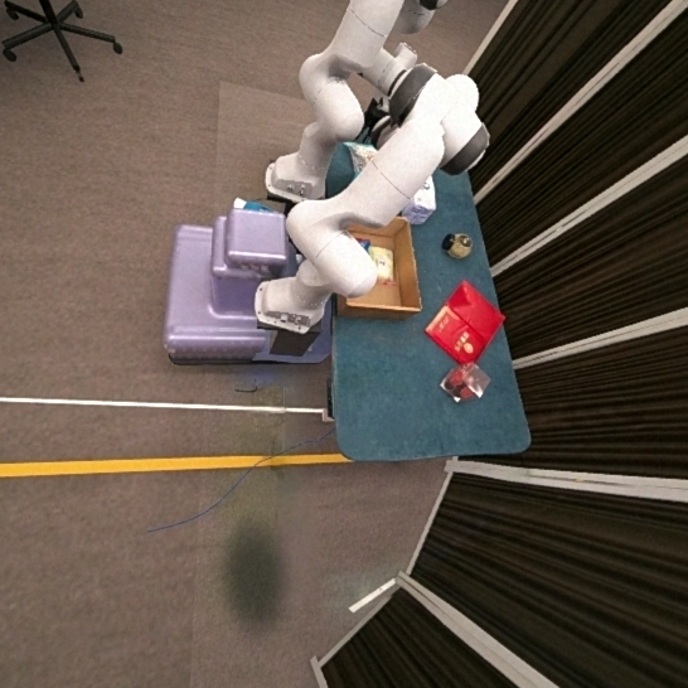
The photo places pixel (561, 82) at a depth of 134.6 cm.
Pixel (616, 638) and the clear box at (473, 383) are 66.8 cm apart.
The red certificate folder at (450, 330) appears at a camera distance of 119.9 cm.
